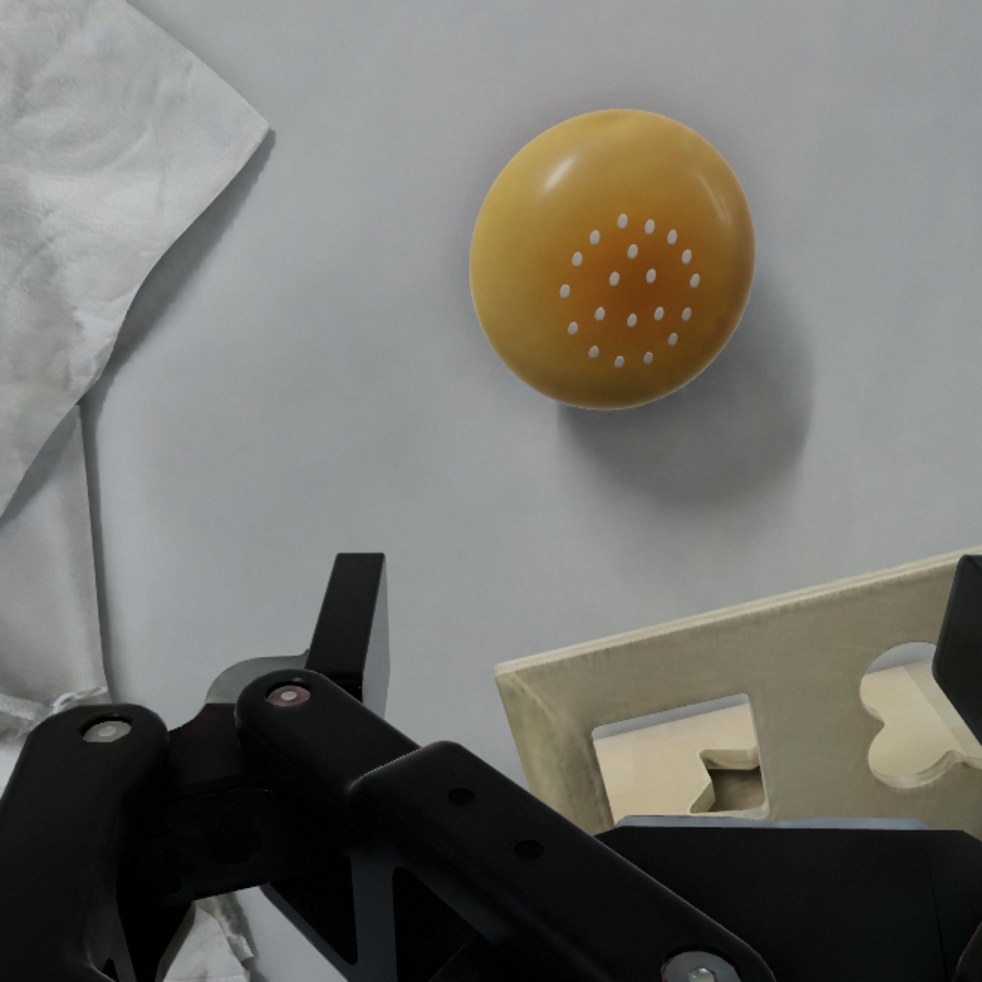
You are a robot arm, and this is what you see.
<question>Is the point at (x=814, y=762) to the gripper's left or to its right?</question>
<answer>Right</answer>
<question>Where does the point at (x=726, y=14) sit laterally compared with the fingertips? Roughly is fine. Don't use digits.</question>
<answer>Right by four centimetres</answer>
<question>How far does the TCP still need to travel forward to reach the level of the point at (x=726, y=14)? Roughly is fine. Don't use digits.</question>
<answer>Sixteen centimetres</answer>
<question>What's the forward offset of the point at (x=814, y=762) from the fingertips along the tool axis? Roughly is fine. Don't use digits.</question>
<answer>Three centimetres</answer>
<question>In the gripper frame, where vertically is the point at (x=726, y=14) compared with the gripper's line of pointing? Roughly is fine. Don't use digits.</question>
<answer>Up by eight centimetres</answer>
